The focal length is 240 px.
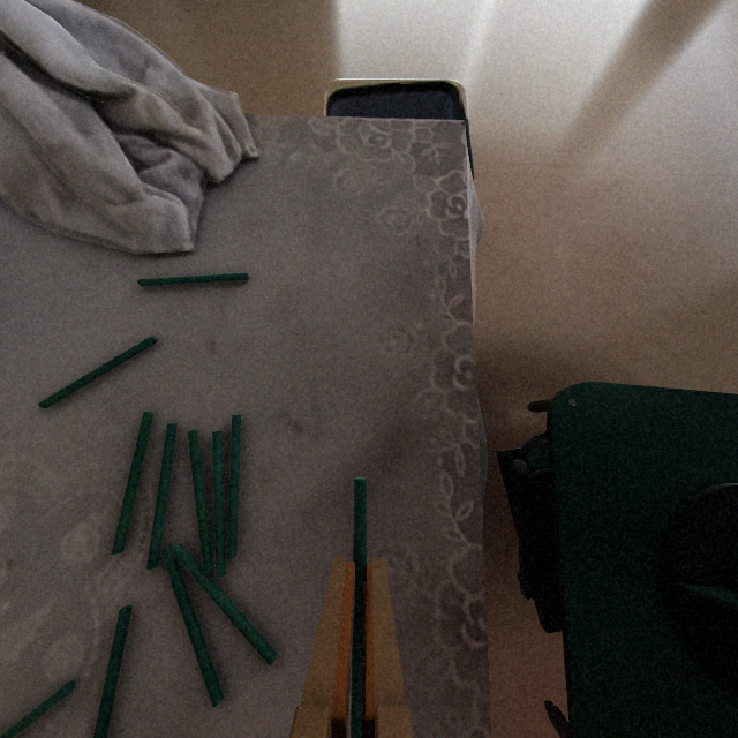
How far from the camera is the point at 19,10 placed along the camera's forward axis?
0.126 meters

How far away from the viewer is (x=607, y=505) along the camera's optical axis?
0.328m

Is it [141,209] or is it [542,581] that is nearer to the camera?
[141,209]

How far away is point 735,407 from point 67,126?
76.3 centimetres

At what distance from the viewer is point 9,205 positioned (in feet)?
0.616

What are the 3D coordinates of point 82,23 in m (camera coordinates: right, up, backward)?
(-0.191, 0.230, -0.163)

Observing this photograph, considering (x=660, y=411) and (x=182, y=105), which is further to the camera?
(x=660, y=411)

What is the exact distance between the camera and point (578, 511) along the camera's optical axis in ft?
1.072

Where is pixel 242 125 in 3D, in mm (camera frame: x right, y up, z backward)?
(-104, 201, -201)

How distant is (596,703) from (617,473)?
0.259 m

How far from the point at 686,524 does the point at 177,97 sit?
684 millimetres

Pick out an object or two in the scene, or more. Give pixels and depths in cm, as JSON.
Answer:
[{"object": "green stick", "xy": [117, 361], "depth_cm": 15.6}]

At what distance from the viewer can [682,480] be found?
33.4cm

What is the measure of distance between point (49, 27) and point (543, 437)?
78.9 centimetres

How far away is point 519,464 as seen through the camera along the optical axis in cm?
50.5

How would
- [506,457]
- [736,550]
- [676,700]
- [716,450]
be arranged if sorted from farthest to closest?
[506,457], [716,450], [736,550], [676,700]

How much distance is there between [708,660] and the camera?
28.0cm

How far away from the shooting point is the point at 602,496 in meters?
0.331
